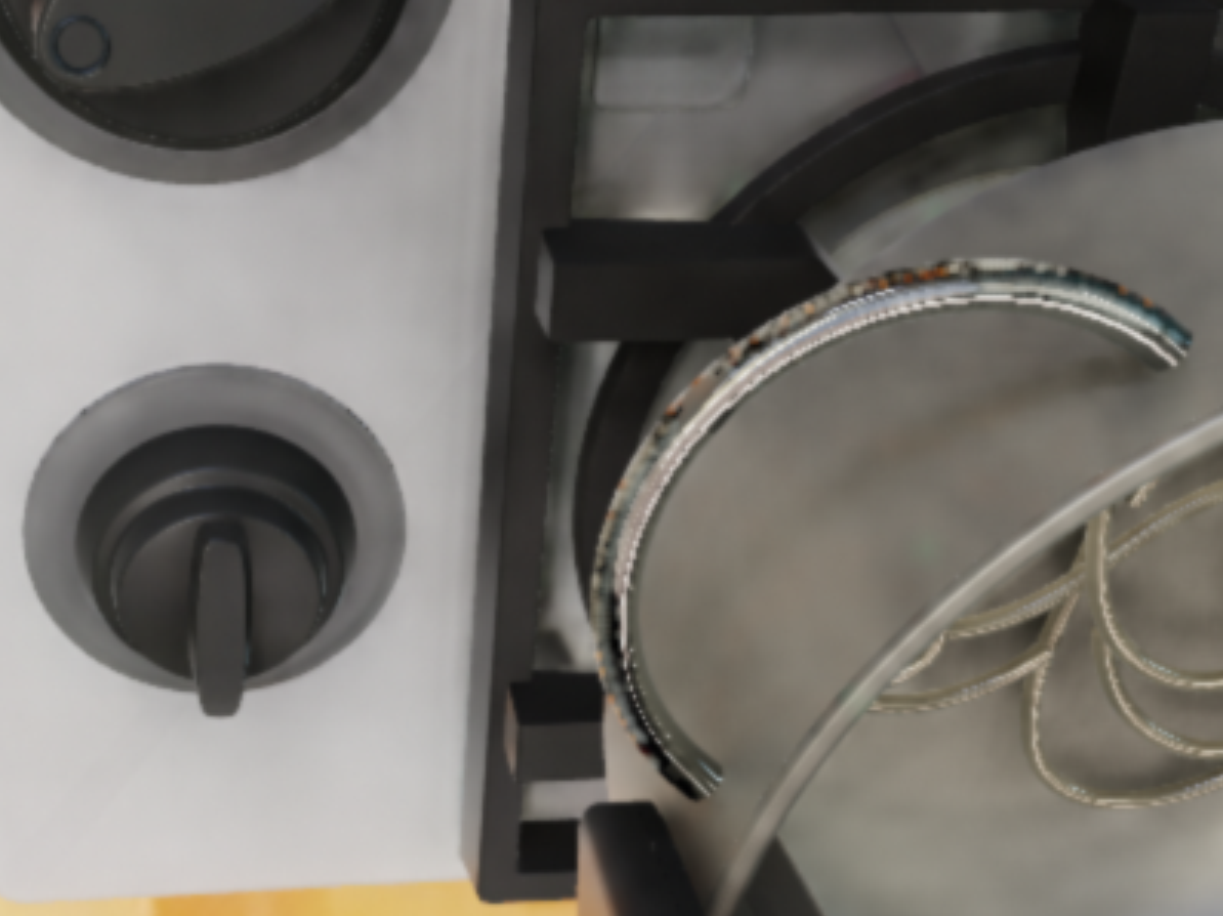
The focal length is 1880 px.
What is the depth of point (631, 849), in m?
0.151
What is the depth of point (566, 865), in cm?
27.6
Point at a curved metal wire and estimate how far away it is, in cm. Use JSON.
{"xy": [1092, 573], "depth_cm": 19.1}
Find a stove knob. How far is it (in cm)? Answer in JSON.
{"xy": [250, 570], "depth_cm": 23.3}
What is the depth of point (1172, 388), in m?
0.127
